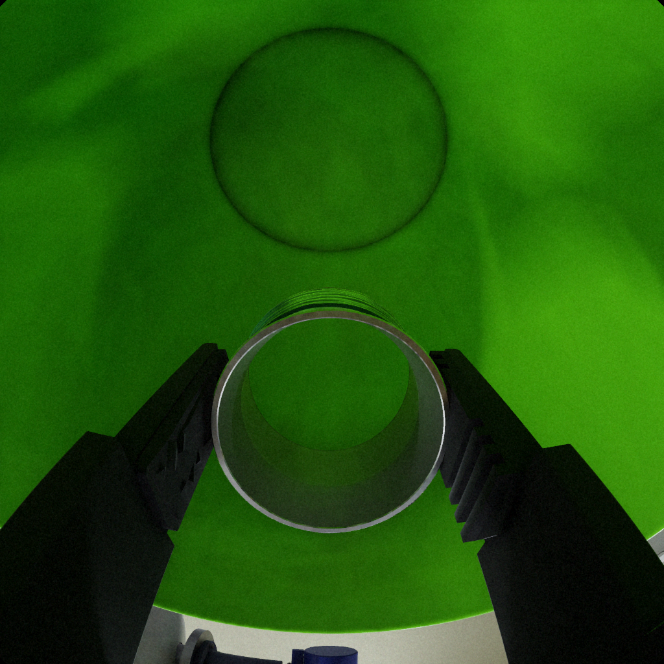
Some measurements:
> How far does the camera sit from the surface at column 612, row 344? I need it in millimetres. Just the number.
94
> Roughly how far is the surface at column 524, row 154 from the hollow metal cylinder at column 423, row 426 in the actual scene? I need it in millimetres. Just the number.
188
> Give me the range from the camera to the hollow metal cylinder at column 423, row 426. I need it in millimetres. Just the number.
64
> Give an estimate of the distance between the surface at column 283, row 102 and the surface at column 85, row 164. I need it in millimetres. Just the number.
201
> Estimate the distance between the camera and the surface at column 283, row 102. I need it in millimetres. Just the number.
247
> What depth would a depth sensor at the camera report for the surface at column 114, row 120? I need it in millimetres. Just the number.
126
